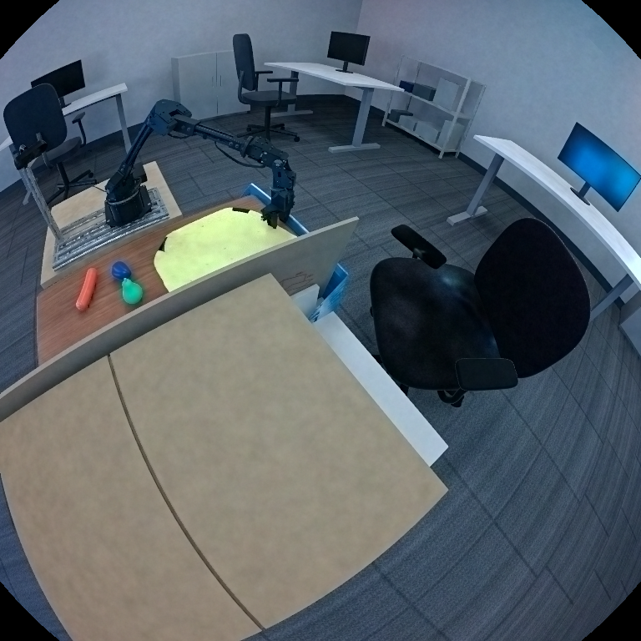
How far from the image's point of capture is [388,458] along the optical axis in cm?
27.4

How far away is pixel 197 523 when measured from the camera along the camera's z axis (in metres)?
0.210

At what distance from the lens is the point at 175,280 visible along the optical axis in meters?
0.529

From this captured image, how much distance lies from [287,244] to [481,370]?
0.500 meters

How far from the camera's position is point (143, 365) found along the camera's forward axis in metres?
0.292

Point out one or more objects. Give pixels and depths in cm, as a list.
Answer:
- red toy sausage (88, 294): 45.9 cm
- cardboard box (197, 516): 21.5 cm

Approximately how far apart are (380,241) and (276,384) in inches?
61.01

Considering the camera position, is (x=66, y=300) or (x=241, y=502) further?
(x=66, y=300)

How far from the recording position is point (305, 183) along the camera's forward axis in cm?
197.7

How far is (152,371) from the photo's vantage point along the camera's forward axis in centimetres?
29.0

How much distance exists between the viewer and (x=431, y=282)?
3.022ft

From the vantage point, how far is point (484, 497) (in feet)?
3.012

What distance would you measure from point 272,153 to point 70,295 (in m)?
0.548

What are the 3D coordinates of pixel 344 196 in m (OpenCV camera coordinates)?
(0.173, -0.901, 1.932)

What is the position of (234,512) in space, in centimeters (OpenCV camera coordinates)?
(-8.3, 18.6, 22.4)

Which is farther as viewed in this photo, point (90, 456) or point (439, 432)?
point (439, 432)

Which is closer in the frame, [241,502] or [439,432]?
[241,502]

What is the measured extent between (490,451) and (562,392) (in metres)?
0.751
